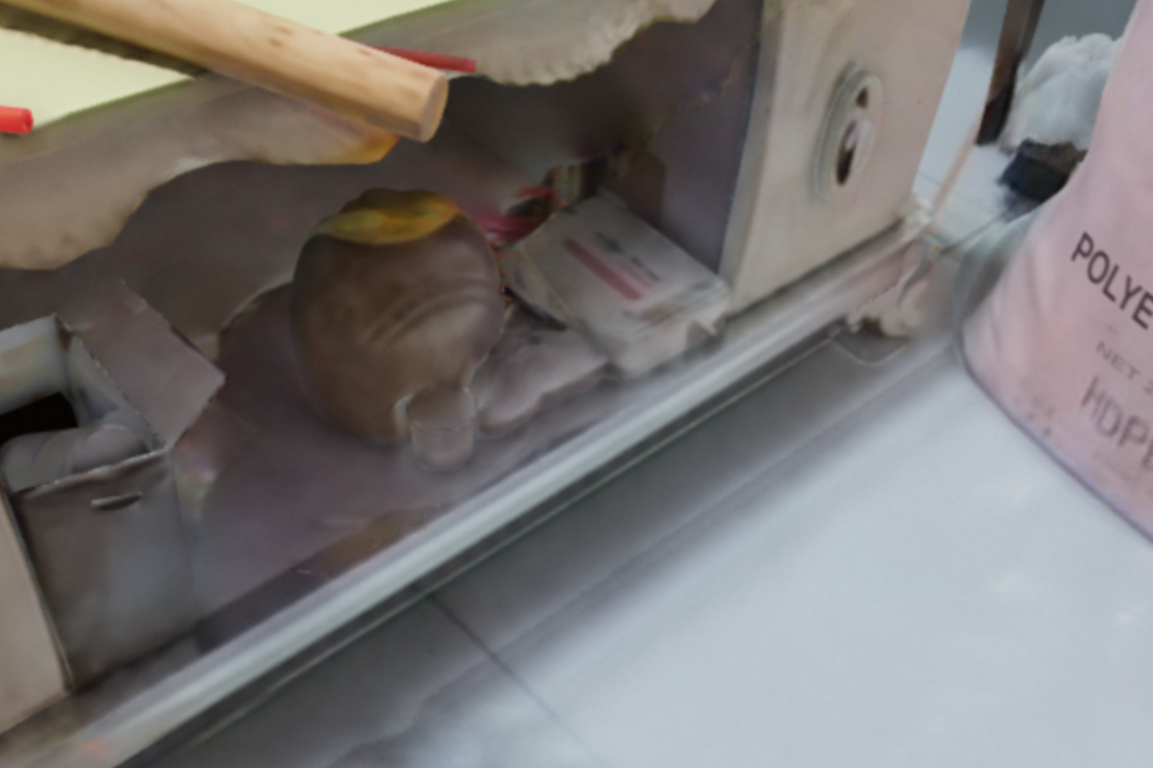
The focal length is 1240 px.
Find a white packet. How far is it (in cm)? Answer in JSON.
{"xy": [591, 255], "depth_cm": 95.2}
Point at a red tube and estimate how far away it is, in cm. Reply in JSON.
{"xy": [20, 116], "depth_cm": 44.0}
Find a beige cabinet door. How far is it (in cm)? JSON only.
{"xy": [864, 120], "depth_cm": 91.6}
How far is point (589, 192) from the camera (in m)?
1.05
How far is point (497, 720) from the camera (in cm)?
84.6
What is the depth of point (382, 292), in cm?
77.7
